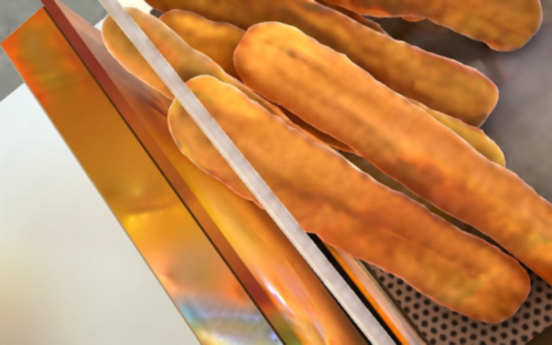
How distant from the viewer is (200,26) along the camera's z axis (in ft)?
1.04

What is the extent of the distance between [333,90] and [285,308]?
11.5cm

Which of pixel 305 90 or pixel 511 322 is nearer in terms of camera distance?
pixel 305 90

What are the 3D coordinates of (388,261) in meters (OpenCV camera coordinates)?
(0.063, 0.050, 0.321)

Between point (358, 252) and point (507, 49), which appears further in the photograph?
point (507, 49)

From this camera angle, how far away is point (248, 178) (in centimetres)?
22.3

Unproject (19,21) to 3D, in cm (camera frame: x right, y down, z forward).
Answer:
(-71.0, -41.6, 158.7)

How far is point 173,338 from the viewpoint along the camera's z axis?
443mm

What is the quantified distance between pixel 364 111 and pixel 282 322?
119 mm

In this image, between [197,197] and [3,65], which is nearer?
[197,197]

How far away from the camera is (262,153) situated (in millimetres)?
280

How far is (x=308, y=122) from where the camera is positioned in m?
0.31

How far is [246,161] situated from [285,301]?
91mm

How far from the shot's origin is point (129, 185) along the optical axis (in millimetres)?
285

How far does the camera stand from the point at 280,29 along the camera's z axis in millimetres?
301

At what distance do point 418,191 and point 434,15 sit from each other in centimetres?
11.5

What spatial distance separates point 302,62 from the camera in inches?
11.87
